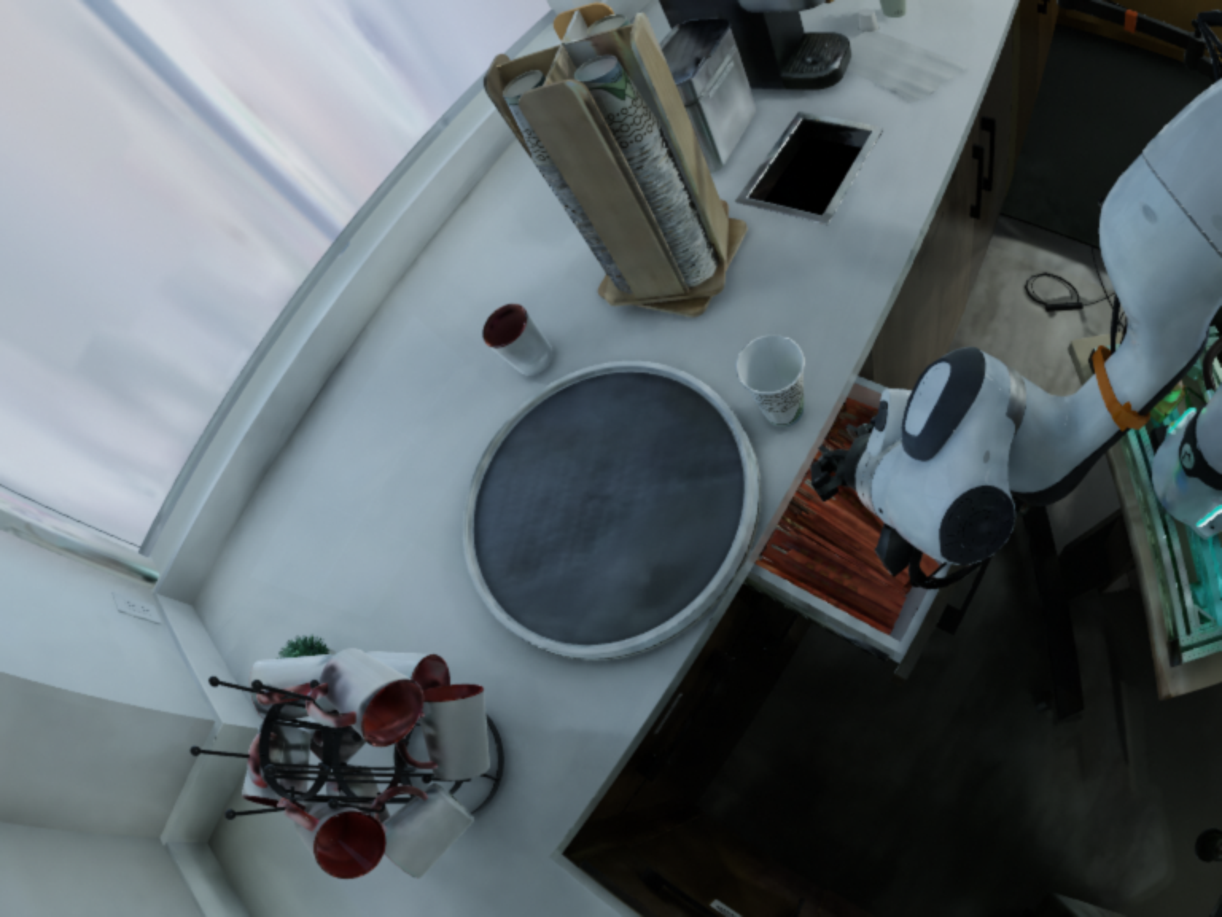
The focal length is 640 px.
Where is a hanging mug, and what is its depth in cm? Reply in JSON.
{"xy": [422, 847], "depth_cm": 64.7}
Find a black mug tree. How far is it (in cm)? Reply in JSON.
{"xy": [330, 761], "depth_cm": 58.4}
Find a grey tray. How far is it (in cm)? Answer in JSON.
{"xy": [568, 545], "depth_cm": 90.7}
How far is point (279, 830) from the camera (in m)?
0.92
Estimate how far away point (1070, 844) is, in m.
1.05
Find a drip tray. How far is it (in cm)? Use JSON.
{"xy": [829, 64], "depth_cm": 110.0}
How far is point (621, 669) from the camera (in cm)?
82.7
